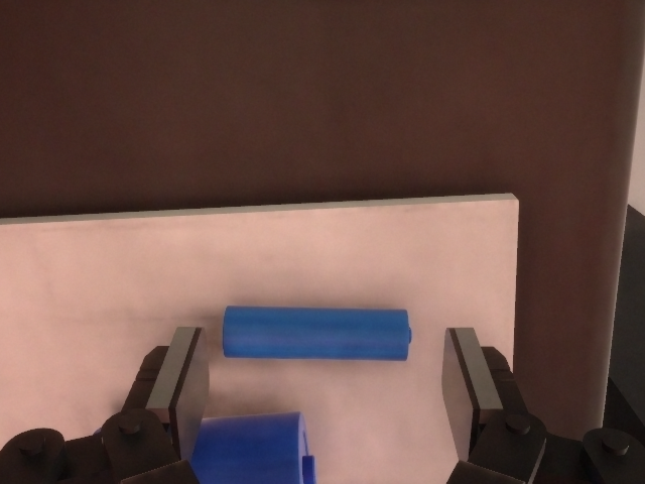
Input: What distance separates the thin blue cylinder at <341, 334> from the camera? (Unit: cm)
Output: It's 18.7cm away.
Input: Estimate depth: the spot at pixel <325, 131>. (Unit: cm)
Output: 19.5cm, roughly.
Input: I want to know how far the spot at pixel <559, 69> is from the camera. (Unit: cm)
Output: About 19.3cm from the camera.
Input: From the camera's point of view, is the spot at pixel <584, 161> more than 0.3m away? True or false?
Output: false
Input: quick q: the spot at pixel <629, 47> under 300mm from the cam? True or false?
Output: true
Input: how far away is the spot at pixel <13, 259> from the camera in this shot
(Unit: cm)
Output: Its depth is about 19.6cm.
